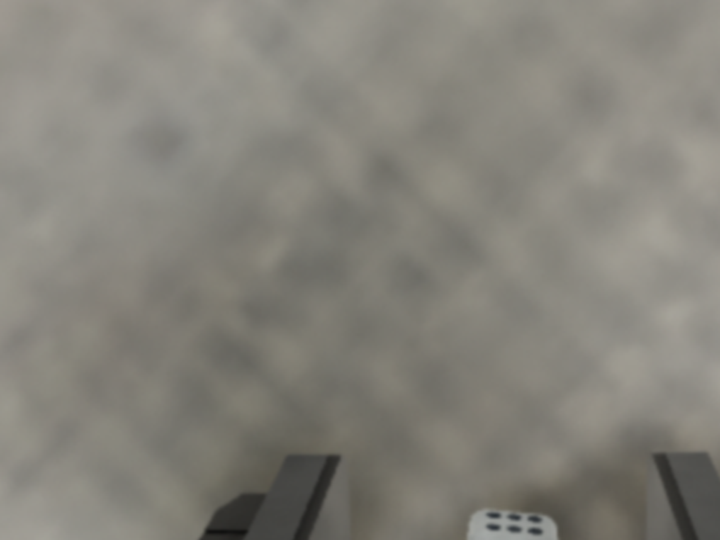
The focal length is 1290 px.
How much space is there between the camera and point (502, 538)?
15.6cm

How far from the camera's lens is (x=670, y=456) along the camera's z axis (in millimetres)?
149

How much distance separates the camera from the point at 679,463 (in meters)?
0.147

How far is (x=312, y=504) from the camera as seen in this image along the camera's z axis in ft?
0.462

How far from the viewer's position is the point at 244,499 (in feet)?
0.503

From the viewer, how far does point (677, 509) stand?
0.135 m

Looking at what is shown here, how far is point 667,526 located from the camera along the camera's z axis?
0.138 m
